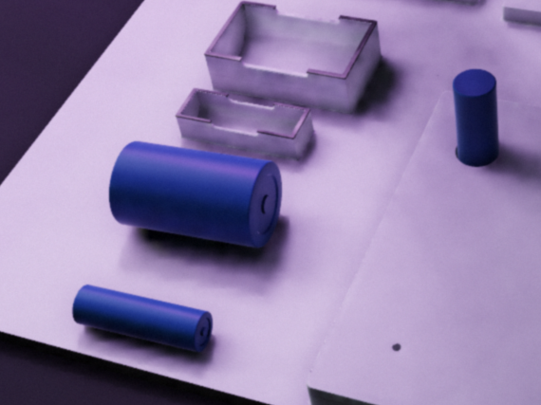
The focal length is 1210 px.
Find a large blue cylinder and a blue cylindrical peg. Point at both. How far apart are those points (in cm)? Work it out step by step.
Large blue cylinder: pixel (211, 193), depth ≈ 44.3 cm
Blue cylindrical peg: pixel (466, 98), depth ≈ 43.8 cm
Gap in the image plane ≈ 10.0 cm
Depth gap = 44.3 - 43.8 = 0.5 cm
Straight-line distance = sqrt(gap in the image plane^2 + depth gap^2) = sqrt(10.0^2 + 0.5^2) = 10.0 cm
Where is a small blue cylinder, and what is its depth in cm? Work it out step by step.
Pixel: (99, 315)
Opposite edges: (74, 301), (211, 333)
Apparent span = sqrt((211 - 74)^2 + (333 - 301)^2) = 141 px
True span ≈ 5.1 cm
Depth = focal length * true span / apparent span = 1210 * 5.1 / 141 = 43.8 cm
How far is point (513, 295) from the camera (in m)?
0.415
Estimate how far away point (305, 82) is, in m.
0.507
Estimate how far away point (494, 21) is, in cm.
54.5
